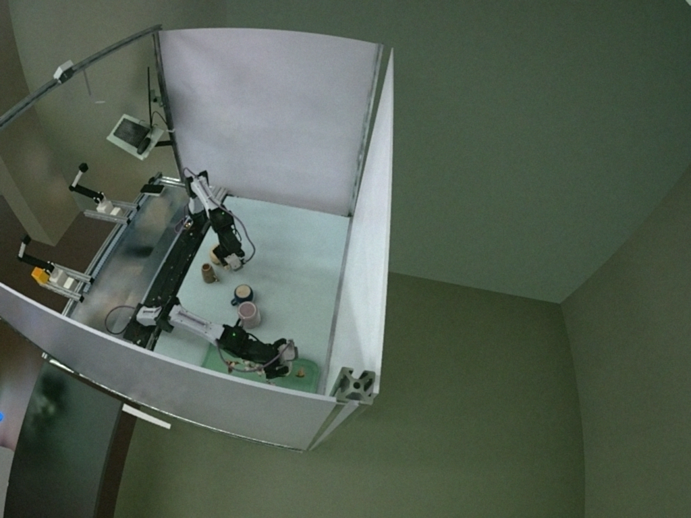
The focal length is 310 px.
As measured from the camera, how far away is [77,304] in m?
1.111

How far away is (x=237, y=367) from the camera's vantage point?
43.81 inches

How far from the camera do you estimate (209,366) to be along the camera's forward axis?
109.0 cm

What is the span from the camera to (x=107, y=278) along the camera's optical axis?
122.9 cm

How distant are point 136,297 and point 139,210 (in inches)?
22.98

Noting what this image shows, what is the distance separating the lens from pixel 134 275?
4.162ft

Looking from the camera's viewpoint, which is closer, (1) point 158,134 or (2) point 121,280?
(2) point 121,280

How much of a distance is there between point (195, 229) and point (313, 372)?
0.934m

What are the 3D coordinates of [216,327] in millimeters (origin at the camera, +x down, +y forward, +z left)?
(205, 866, 385)

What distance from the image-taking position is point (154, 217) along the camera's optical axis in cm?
149.9

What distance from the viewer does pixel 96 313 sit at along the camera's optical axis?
43.70 inches

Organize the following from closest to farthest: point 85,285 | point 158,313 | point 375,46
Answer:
1. point 158,313
2. point 375,46
3. point 85,285

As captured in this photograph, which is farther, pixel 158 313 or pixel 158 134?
pixel 158 134

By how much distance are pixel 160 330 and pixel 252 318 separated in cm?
43.9

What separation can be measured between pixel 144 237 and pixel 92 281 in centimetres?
37.4

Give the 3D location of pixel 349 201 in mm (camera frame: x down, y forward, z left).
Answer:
(-308, 1650, -23)

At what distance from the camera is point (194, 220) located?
4.775ft
